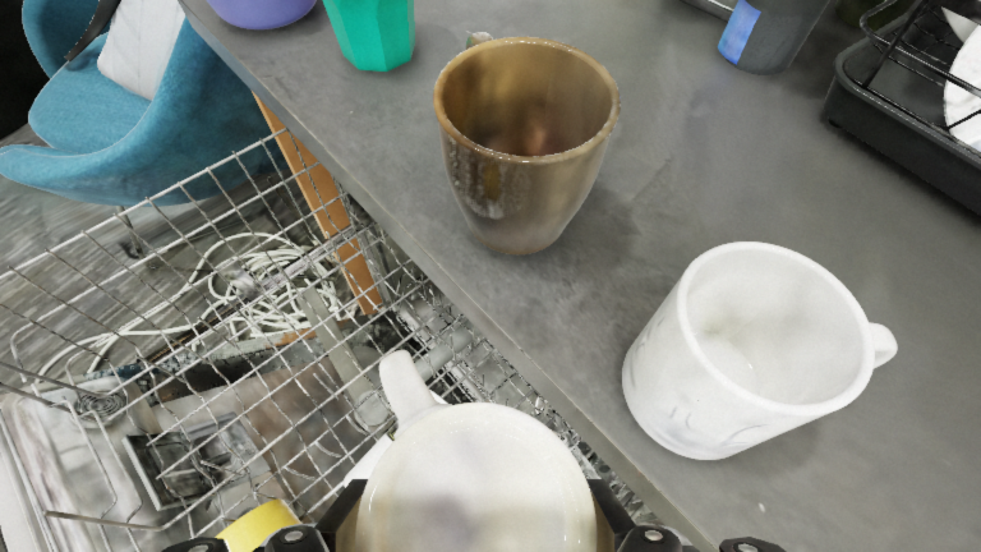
Query: If I want the jaws centered on the black dish rack @ column 973, row 13 vertically in the wrist view, how far up or down do I go?
(A) 23.2 cm up (B) 23.2 cm down
Result: (A)
Query: up or down, gripper frame, gripper line to the brown mug @ column 507, row 128, how far
(A) 18.4 cm down (B) 18.4 cm up
Result: (B)
Query: how far left or right do the fingers have to go to be in line with the black tray @ column 874, row 113
(A) 28.6 cm left (B) 28.6 cm right
Result: (B)
Query: Work out how the tool tip must move in its own frame to touch the white mug @ column 768, row 367.
(A) 15.8 cm right, then 3.0 cm down, then 10.2 cm forward (B) 15.8 cm right, then 3.0 cm up, then 10.2 cm forward (C) 15.8 cm left, then 3.0 cm up, then 10.2 cm forward (D) 15.8 cm left, then 3.0 cm down, then 10.2 cm forward
Result: (B)
